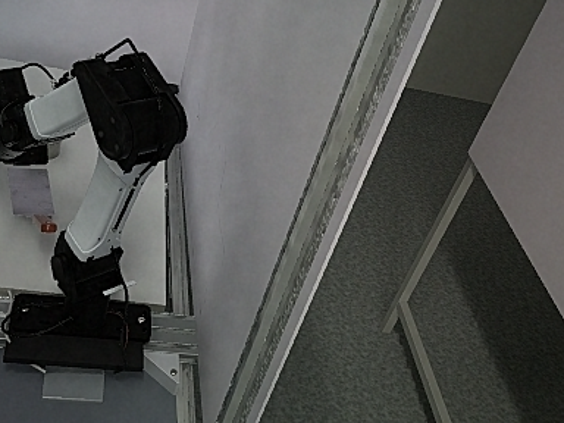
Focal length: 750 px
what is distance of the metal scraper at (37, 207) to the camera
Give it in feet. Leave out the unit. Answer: 4.3
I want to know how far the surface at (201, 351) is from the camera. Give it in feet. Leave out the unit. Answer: 3.9
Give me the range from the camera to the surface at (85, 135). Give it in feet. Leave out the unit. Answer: 5.0
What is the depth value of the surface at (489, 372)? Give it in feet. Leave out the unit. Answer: 8.0
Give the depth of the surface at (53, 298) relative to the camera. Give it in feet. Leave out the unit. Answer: 3.7
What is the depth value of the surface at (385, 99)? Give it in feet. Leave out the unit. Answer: 2.1
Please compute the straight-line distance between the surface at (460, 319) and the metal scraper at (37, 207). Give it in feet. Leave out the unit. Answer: 5.7
